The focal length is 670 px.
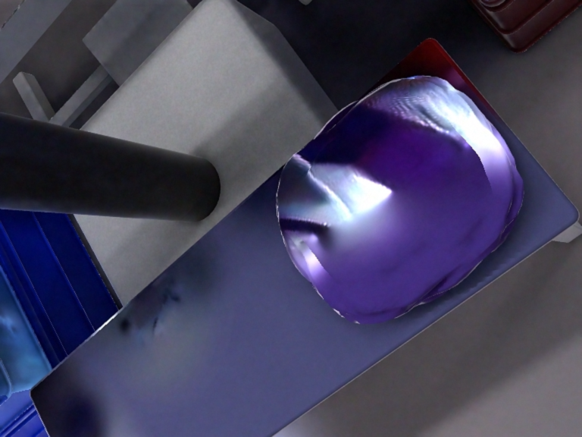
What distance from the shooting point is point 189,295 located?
44.53 inches

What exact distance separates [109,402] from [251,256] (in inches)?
15.39

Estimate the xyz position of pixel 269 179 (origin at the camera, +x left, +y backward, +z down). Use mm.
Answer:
(34, -1072, -62)

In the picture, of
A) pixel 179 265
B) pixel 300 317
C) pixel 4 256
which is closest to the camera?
pixel 300 317

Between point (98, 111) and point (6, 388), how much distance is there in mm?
589

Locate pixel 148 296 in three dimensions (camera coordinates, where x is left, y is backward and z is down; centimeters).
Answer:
(24.7, -116.9, 13.5)

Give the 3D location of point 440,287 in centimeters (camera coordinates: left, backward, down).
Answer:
(-20.1, -90.3, 9.2)

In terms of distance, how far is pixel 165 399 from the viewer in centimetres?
114.4

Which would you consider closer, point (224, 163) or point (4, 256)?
point (224, 163)

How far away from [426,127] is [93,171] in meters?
0.479

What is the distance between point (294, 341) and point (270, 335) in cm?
4.2

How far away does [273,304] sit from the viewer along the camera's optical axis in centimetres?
105.9

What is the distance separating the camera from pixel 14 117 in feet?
2.915

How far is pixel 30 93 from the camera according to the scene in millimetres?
1811

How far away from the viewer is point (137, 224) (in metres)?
1.369

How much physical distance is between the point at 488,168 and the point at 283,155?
450 mm

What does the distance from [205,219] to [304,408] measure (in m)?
0.435

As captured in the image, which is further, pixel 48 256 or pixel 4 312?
pixel 48 256

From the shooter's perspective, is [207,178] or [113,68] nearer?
[207,178]

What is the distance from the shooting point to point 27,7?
1.418 meters

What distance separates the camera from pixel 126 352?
118.6cm

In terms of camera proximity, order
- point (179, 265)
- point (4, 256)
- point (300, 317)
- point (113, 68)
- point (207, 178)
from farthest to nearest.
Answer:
point (113, 68), point (4, 256), point (207, 178), point (179, 265), point (300, 317)

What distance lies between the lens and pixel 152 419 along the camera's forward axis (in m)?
1.154
